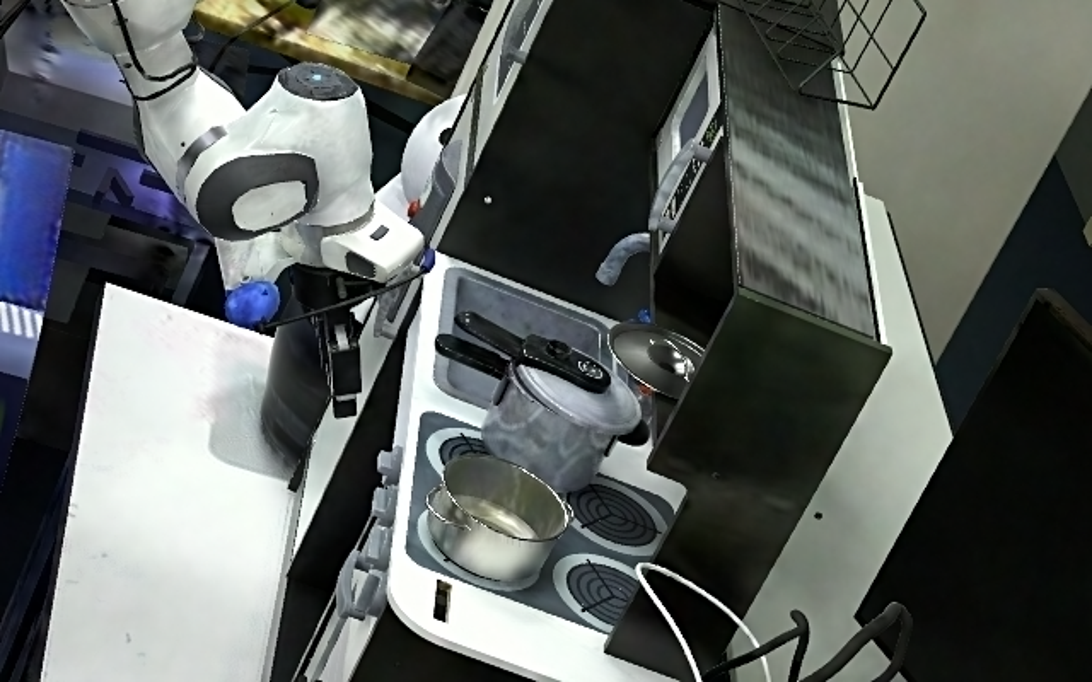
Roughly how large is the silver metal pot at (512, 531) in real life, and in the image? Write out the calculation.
Actual size ≈ 11.4 cm
Edges: (441, 482), (549, 554)
Apparent size = sqrt((549 - 441)^2 + (554 - 482)^2) = 130 px
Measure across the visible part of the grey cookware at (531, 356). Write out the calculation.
Actual size ≈ 19.3 cm
Edges: (462, 310), (636, 426)
Apparent size = sqrt((636 - 462)^2 + (426 - 310)^2) = 209 px
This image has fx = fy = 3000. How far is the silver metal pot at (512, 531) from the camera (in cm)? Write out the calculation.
Distance = focal length * actual size / apparent size = 3000 * 11.4 / 130 = 263.1 cm
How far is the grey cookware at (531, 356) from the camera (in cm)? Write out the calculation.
Distance = focal length * actual size / apparent size = 3000 * 19.3 / 209 = 277.0 cm
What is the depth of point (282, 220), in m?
2.63
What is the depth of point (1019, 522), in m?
2.60
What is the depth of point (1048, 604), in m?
2.57
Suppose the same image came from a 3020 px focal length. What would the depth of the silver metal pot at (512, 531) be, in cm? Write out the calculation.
Distance = focal length * actual size / apparent size = 3020 * 11.4 / 130 = 264.8 cm
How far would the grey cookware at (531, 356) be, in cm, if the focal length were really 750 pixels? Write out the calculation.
Distance = focal length * actual size / apparent size = 750 * 19.3 / 209 = 69.3 cm
